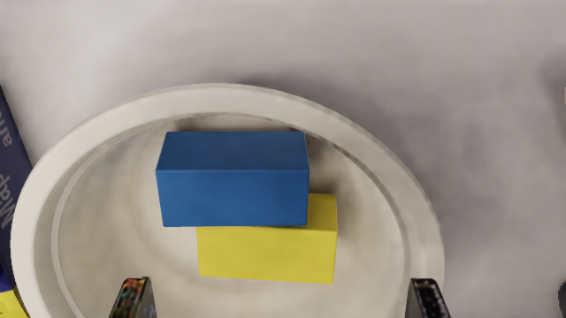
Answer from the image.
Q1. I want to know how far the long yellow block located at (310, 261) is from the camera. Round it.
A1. Around 0.21 m.

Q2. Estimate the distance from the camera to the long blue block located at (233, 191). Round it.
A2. Around 0.20 m.

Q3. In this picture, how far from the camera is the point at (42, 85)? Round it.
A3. Around 0.22 m.

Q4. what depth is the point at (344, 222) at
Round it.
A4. Around 0.24 m.

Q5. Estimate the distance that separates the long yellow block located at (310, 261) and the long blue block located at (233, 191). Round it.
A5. Around 0.05 m.

